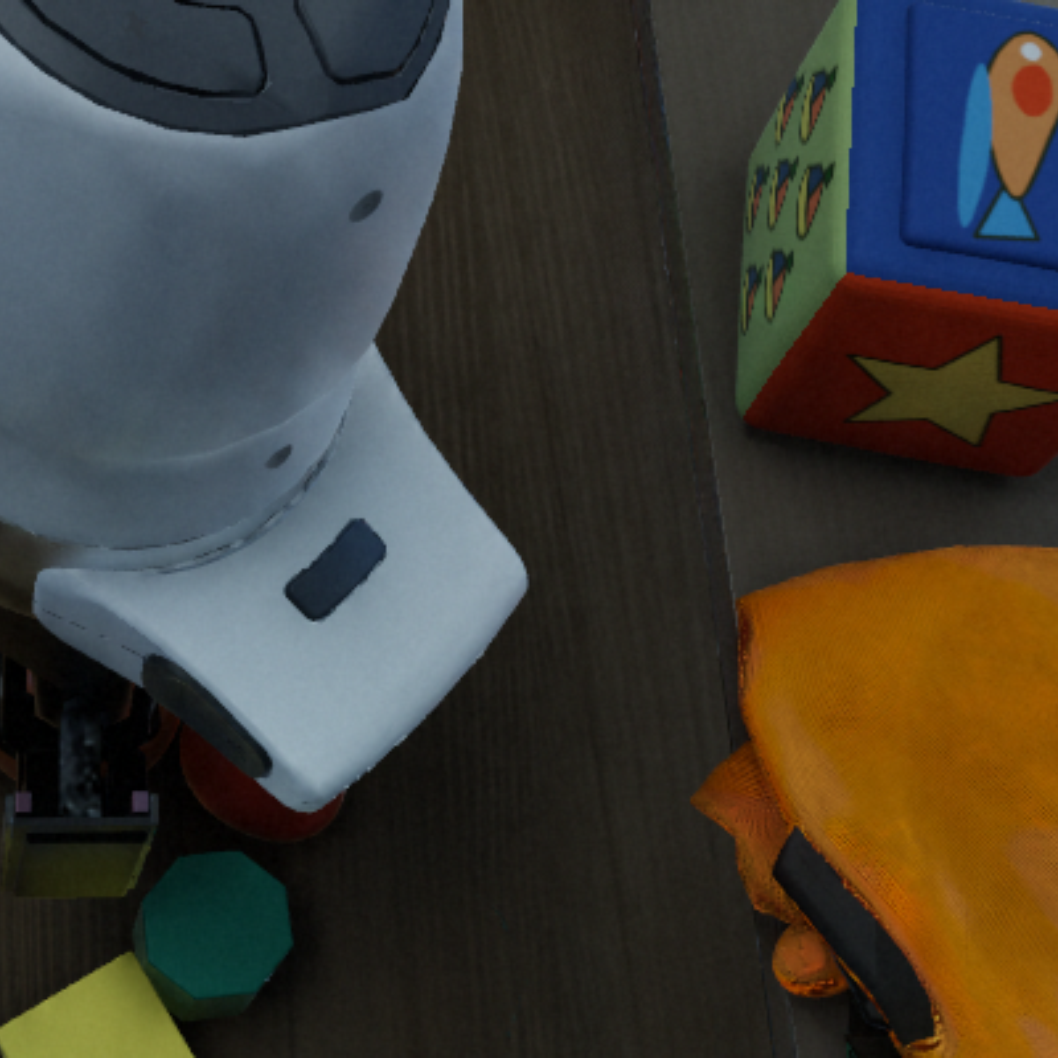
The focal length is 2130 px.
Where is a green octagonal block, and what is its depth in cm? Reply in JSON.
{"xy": [199, 913], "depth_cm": 54.6}
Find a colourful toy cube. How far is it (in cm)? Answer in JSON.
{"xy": [982, 175], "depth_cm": 45.2}
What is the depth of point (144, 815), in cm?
46.9
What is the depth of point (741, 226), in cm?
54.0
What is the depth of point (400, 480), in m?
0.401
